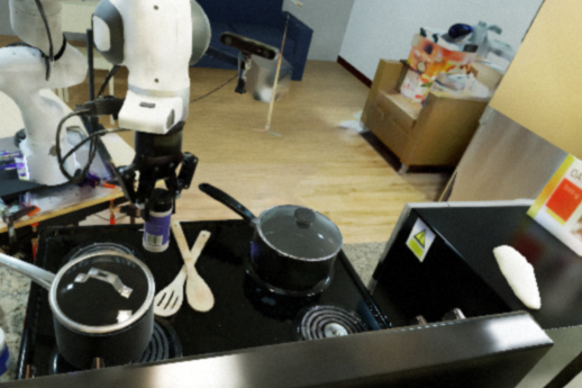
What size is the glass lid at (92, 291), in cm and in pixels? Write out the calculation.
Real size ≈ 17.7 cm
Edge pixels: (49, 291), (154, 291)
Size in pixels = 154 - 49 = 105 px
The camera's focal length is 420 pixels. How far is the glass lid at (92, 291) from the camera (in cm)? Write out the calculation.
Depth = focal length · real size / size in pixels = 420 · 17.7 / 105 = 70.8 cm
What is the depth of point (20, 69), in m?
1.060
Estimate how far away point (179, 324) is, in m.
0.864
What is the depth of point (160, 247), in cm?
73.6
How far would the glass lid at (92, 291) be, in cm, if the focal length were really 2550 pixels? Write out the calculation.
Depth = focal length · real size / size in pixels = 2550 · 17.7 / 105 = 429.9 cm
